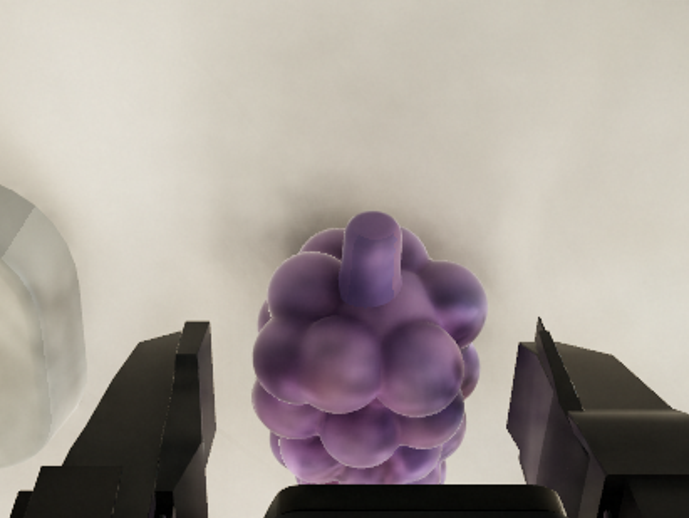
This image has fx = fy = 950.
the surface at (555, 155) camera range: 167 millimeters
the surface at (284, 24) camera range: 153 millimeters
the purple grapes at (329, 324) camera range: 146 millimeters
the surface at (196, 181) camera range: 167 millimeters
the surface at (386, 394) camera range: 146 millimeters
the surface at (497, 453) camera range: 204 millimeters
